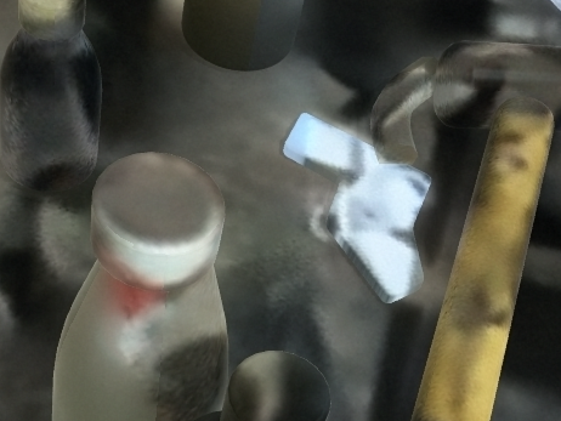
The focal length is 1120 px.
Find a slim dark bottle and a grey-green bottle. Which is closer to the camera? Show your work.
Slim dark bottle: pixel (33, 75), depth ≈ 41.8 cm
Grey-green bottle: pixel (169, 373), depth ≈ 27.8 cm
Comparison: 27.8 < 41.8
Closer: grey-green bottle
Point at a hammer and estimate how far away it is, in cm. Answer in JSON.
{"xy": [476, 86], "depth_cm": 49.5}
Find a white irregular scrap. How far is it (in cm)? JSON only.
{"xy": [392, 269], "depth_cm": 45.9}
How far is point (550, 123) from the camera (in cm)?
49.3
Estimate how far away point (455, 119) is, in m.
0.51
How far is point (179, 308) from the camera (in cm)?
26.6
